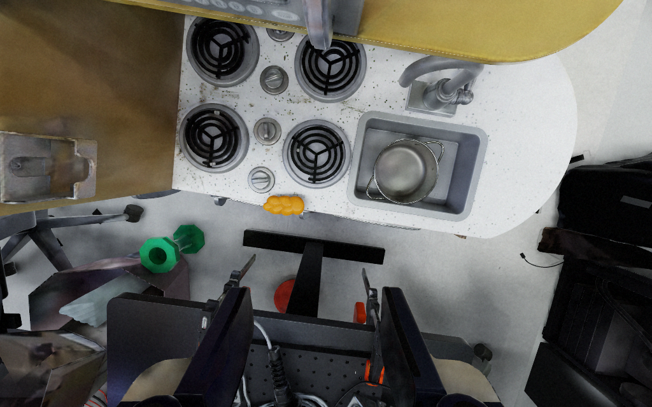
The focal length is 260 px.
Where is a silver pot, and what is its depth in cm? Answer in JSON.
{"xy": [407, 184], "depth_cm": 59.0}
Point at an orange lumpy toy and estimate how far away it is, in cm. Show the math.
Position in the image: (276, 207)
Opposite edges: (262, 204), (304, 206)
Size in the image = sqrt((304 - 262)^2 + (206 - 204)^2) = 42 px
Real size: about 8.2 cm
Depth = focal length * real size / size in the image = 260 * 8.2 / 42 = 50.8 cm
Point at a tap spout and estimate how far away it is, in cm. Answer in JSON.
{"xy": [433, 61], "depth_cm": 31.5}
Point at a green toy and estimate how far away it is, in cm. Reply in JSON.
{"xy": [162, 252], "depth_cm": 98.7}
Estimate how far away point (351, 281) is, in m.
1.157
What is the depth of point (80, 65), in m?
0.310
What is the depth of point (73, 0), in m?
0.290
